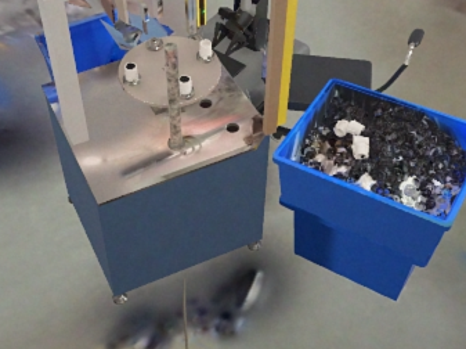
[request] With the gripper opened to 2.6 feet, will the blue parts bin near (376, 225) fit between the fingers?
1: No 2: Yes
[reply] 2
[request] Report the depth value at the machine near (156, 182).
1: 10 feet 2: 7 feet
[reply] 2
